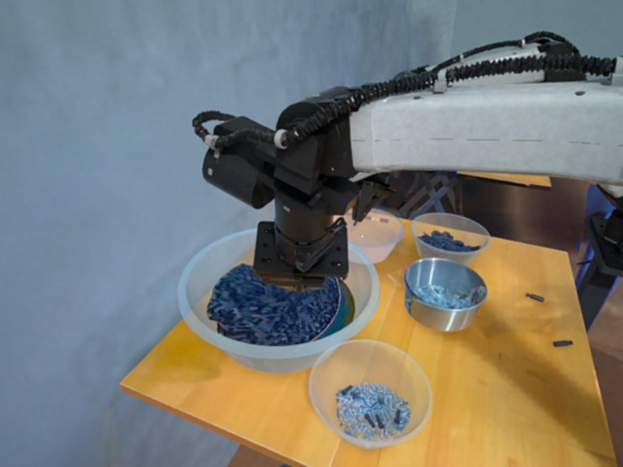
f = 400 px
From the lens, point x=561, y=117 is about 229 mm away.
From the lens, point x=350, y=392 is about 509 mm away.
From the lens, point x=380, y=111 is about 273 mm away.
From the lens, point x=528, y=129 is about 240 mm away.
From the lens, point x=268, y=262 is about 427 mm away.
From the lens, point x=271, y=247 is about 439 mm away.
